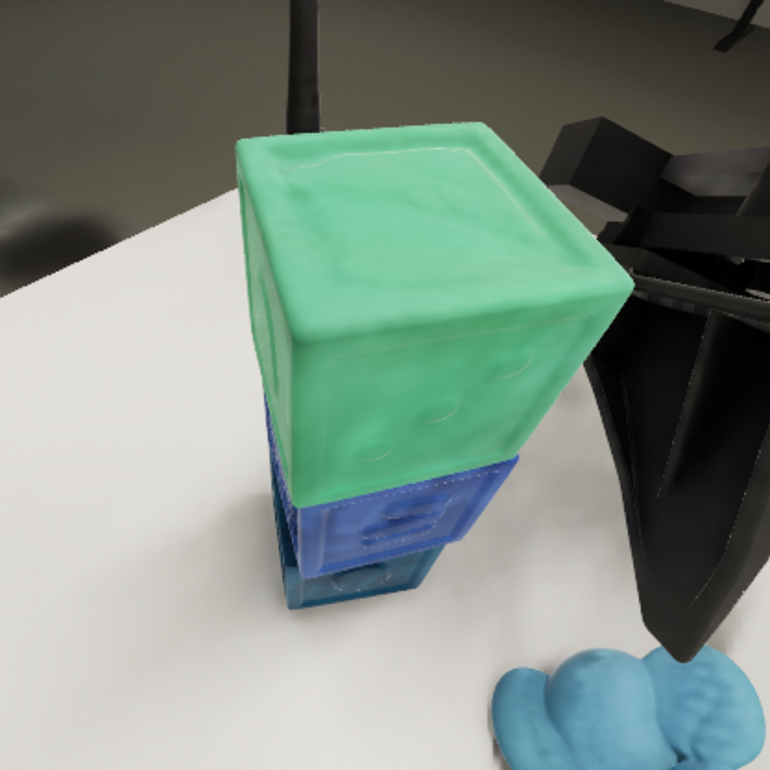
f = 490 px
Looking through the camera, the blue block located at (379,523) is about 12.9 centimetres away.
Edge to edge, the green block located at (388,362) spans 6.6 centimetres.
The depth of the green block located at (388,362) is 7.4 centimetres.
